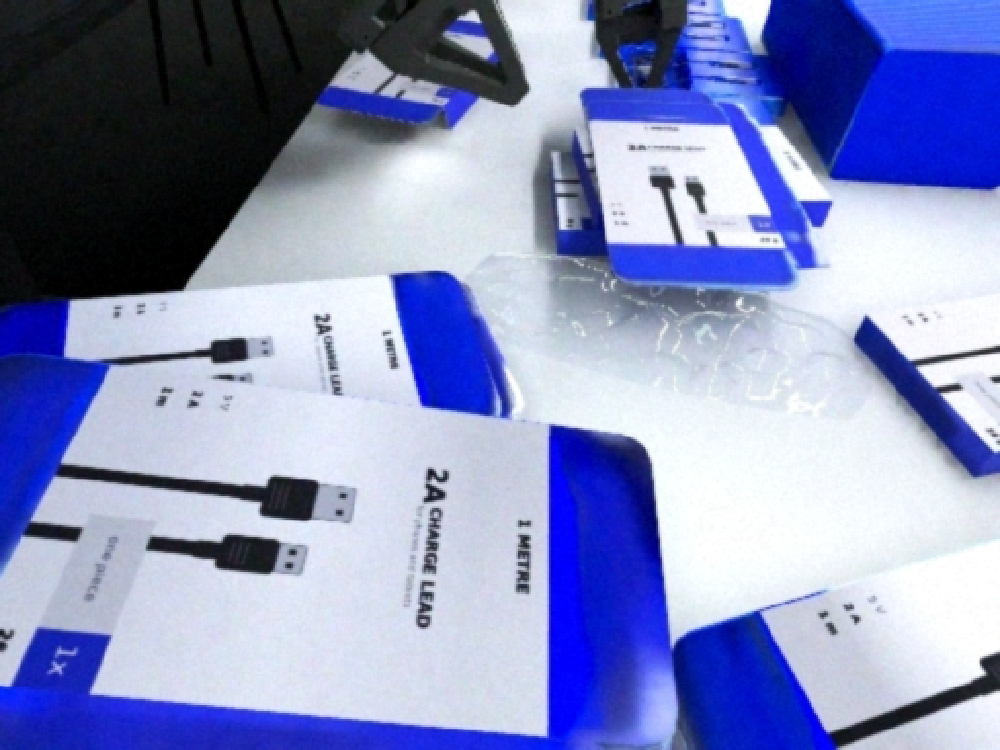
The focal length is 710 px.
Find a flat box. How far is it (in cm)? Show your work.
Location: (737, 206)
Opposite edges: (600, 195), (794, 195)
Size in the image = 794 - 600 = 194 px
Actual size ≈ 12.3 cm
Distance from the camera = focal length × actual size / size in the image = 710 × 12.3 / 194 = 45.0 cm
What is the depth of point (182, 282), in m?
1.615
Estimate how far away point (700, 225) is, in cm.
41.9
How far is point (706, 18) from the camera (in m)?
0.746
